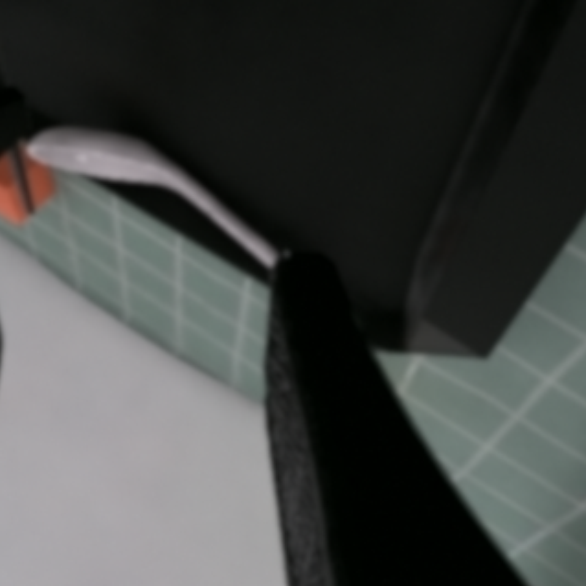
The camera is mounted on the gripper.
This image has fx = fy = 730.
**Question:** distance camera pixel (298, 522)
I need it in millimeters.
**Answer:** 84 millimeters.

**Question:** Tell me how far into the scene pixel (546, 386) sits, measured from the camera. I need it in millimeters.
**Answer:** 322 millimeters.

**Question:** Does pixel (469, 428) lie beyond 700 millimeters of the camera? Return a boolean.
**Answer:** False

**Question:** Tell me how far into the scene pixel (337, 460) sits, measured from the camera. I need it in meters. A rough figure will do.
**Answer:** 0.07 meters.

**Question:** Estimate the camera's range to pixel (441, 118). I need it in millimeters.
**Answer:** 238 millimeters.

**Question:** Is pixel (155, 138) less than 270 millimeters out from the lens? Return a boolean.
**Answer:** False

